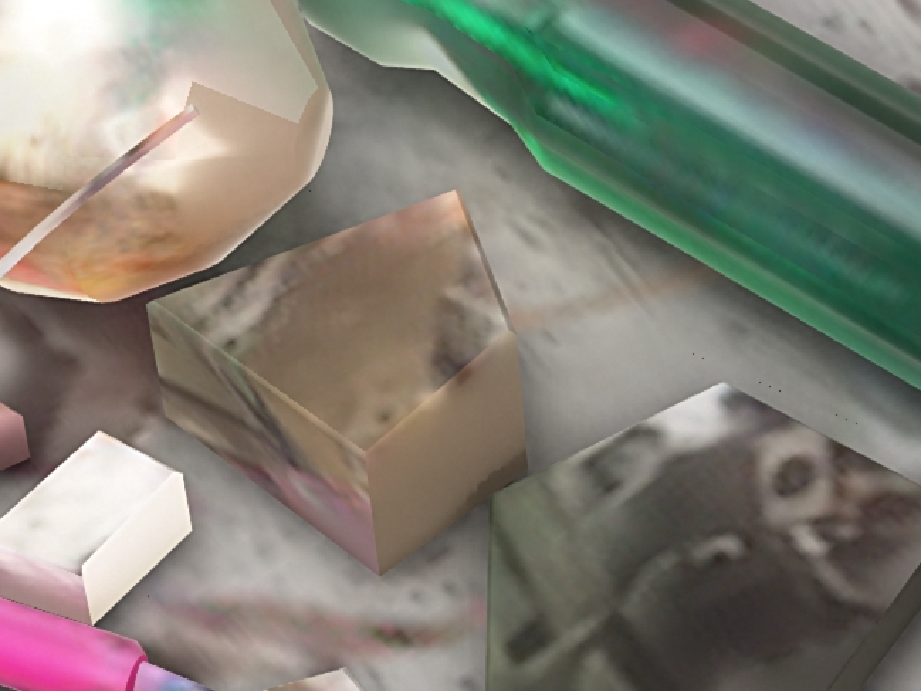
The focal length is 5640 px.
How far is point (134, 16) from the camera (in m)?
0.556
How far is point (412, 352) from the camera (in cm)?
55.3
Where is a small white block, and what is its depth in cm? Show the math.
Position in the image: (117, 517)
Edges: (38, 485), (133, 585)
Size in the image = √((133 - 38)² + (585 - 485)²) = 138 px
Physical size ≈ 1.4 cm
Distance from the camera = focal length · physical size / size in the image = 5640 · 1.4 / 138 = 57.2 cm
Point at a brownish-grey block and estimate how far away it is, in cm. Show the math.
Position in the image: (345, 362)
Edges: (294, 248), (407, 555)
Size in the image = √((407 - 294)² + (555 - 248)²) = 327 px
Physical size ≈ 3.3 cm
Distance from the camera = focal length · physical size / size in the image = 5640 · 3.3 / 327 = 56.9 cm
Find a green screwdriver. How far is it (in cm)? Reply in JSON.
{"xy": [630, 118], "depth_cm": 57.0}
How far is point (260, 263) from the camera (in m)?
0.561
